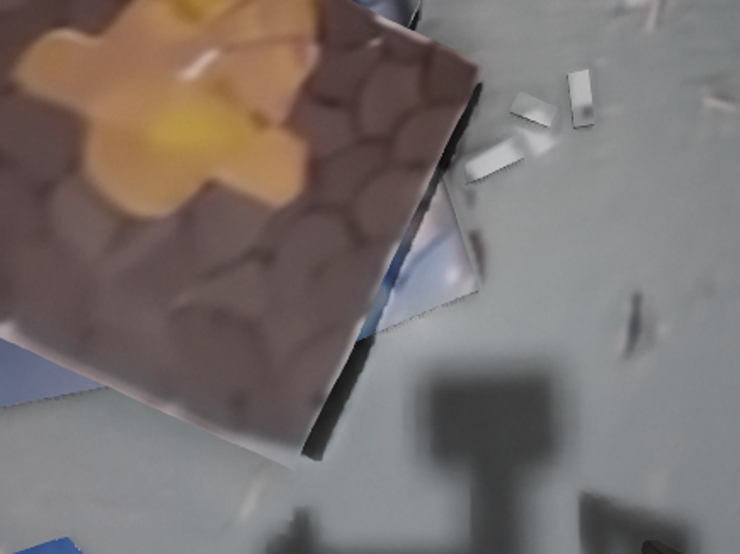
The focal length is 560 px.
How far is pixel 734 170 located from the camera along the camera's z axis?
0.181 m

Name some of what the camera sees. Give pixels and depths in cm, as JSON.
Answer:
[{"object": "small white rectangular scrap", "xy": [580, 94], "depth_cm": 18.7}]

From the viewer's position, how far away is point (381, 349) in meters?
0.187

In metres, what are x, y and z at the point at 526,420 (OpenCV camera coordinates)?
(0.051, 0.047, 0.180)

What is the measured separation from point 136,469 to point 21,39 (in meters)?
0.138

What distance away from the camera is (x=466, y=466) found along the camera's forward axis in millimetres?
180

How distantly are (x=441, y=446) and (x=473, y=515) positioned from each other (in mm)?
25

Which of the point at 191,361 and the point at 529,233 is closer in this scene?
the point at 191,361

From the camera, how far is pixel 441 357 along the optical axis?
0.185 metres

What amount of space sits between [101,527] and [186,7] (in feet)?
0.560

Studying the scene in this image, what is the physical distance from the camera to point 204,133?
0.569 ft

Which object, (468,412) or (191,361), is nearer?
(191,361)

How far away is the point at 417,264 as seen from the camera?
0.186 metres

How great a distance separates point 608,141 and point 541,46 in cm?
4.0

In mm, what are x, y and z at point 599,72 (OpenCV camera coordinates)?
(78, -69, 190)

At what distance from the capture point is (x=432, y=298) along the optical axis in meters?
0.184

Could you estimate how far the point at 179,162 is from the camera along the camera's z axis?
0.562 ft
